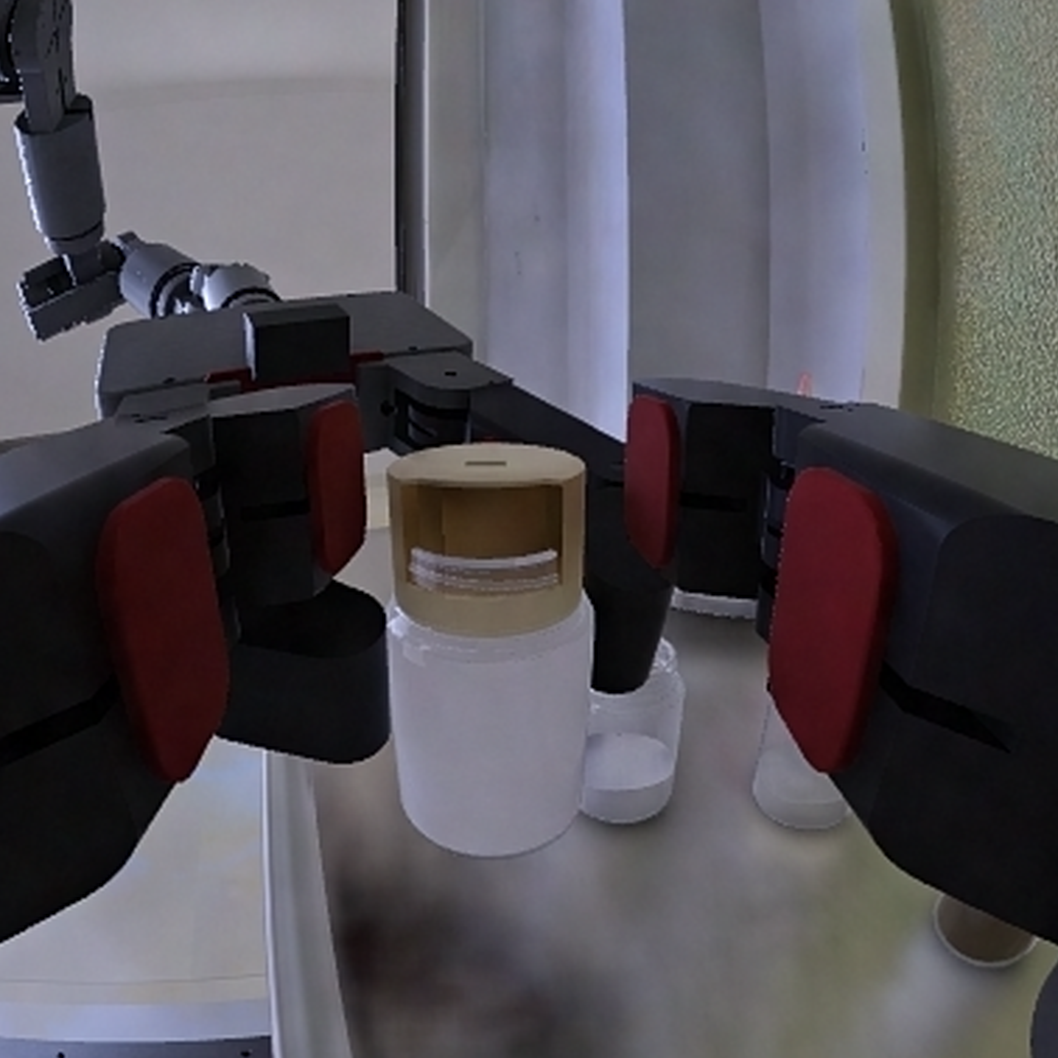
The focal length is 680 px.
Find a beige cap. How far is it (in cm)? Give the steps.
Pixel: (530, 513)
Endpoints: (392, 537), (584, 537)
Span in pixels = 584 - 392 = 192 px
Actual span ≈ 4.3 cm
Depth = focal length * actual span / span in pixels = 680 * 4.3 / 192 = 15.2 cm
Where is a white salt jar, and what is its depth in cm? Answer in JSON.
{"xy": [510, 717], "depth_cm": 15.2}
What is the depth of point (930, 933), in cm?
20.7
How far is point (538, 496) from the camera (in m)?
0.147
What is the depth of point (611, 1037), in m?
0.185
